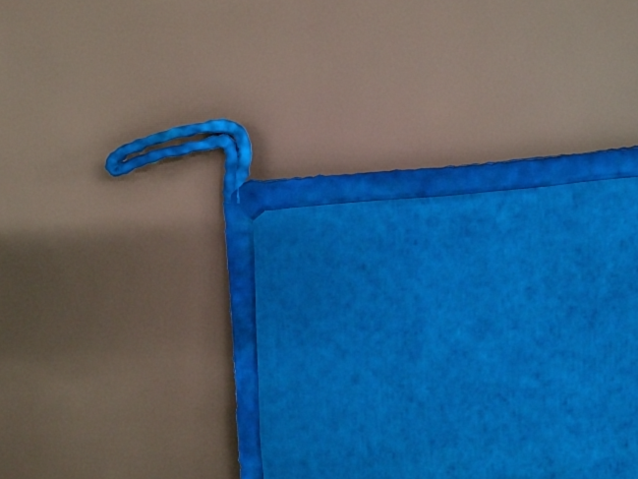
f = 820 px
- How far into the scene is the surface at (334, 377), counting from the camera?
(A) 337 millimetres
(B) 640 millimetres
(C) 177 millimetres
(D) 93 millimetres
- (C) 177 millimetres
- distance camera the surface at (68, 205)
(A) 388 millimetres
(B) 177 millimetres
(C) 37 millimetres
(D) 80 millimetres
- (B) 177 millimetres
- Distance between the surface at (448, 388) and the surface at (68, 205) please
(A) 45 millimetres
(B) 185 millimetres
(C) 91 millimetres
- (C) 91 millimetres
